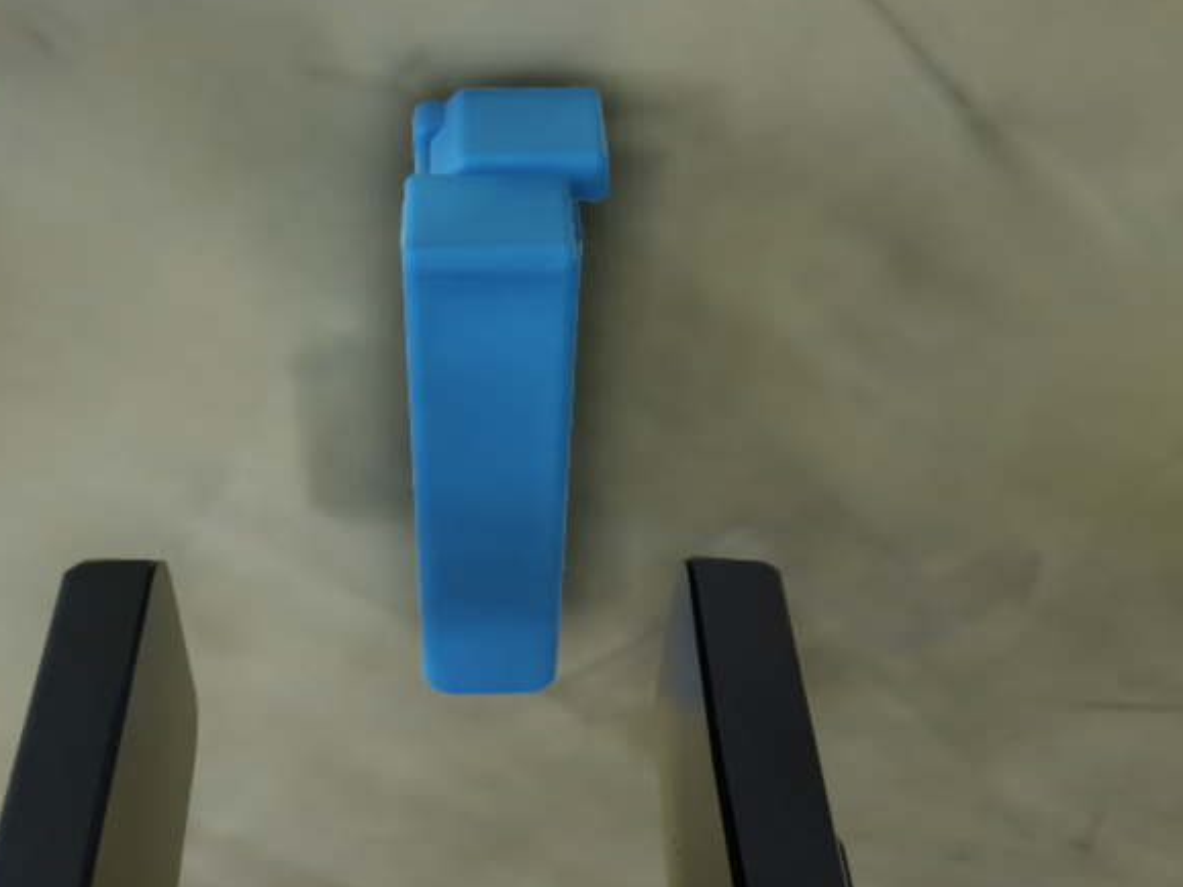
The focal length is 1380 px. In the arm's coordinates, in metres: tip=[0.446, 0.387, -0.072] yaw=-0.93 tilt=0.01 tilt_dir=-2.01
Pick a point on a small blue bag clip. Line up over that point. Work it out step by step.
Small blue bag clip: at (487, 448)
Spot straight below the gripper: (428, 530)
Error right in the picture ~ 0.004 m
Error up in the picture ~ 0.009 m
Picture right, in the arm's axes = (cos(yaw), sin(yaw)) = (cos(-0.93), sin(-0.93)) = (0.598, -0.802)
Picture up, in the arm's axes = (-sin(yaw), cos(yaw)) = (0.802, 0.598)
Move = error right * picture right + error up * picture up = 0.004 * (0.598, -0.802) + 0.009 * (0.802, 0.598) = (0.010, 0.002) m
Goal = tip + move = (0.446, 0.387) + (0.010, 0.002) = (0.456, 0.389) m
Length of the move = sqrt(0.010**2 + 0.002**2) = 0.010 m
Lined up already (within 0.02 m)? 0.010 < 0.02, so yes
